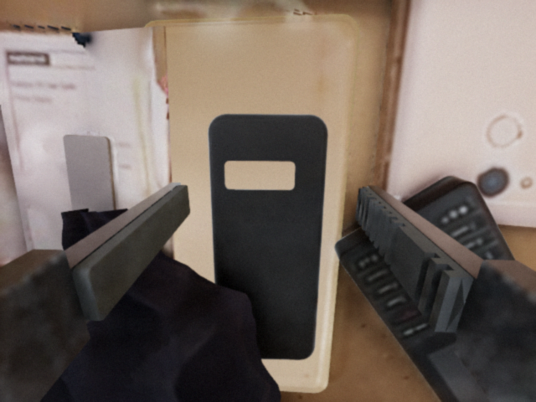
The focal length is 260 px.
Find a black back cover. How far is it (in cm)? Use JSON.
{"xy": [274, 241], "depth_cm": 11.0}
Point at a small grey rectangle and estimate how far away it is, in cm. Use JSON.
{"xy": [85, 193], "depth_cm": 11.3}
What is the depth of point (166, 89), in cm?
9.6
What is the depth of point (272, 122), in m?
0.098
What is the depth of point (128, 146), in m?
0.107
